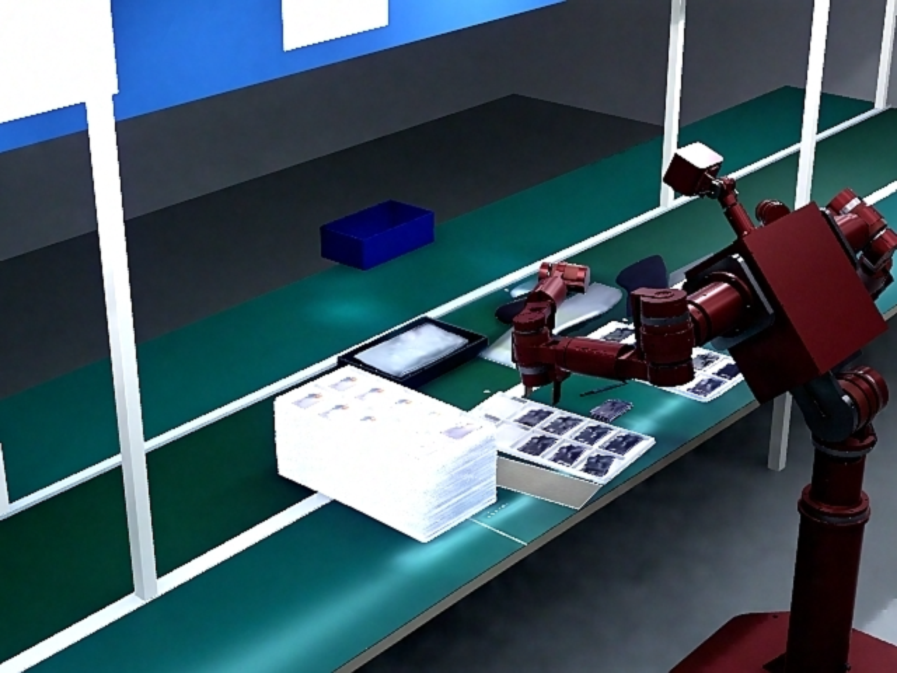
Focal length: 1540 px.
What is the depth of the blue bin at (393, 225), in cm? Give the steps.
Real size ≈ 35.0 cm
Edge pixels: (321, 256), (434, 213)
Size in pixels = √((434 − 321)² + (256 − 213)²) = 121 px
Distance = focal length × real size / size in pixels = 1540 × 35.0 / 121 = 445.5 cm
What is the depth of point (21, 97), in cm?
254.7
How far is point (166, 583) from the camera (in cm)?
281.1
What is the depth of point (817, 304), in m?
2.984
